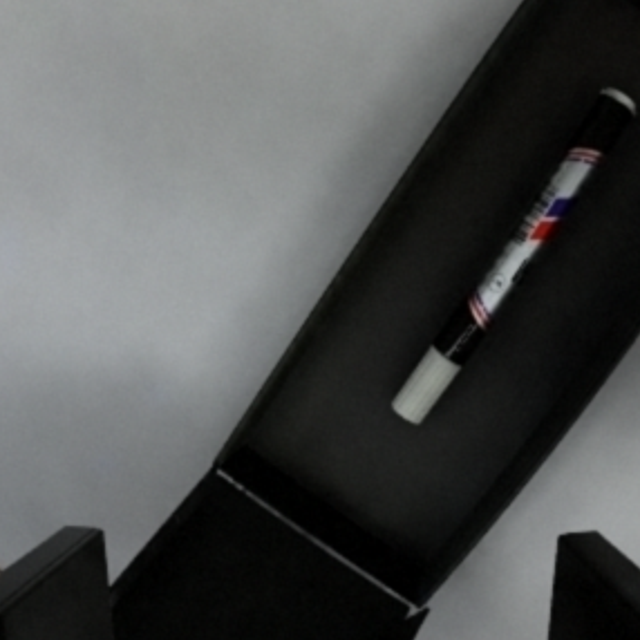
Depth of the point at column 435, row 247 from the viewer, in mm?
251 millimetres
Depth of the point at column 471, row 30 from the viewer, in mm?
241 millimetres
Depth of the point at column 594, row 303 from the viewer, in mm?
239 millimetres
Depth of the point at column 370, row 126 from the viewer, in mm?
254 millimetres
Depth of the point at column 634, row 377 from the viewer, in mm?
240 millimetres
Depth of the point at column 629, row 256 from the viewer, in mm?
235 millimetres
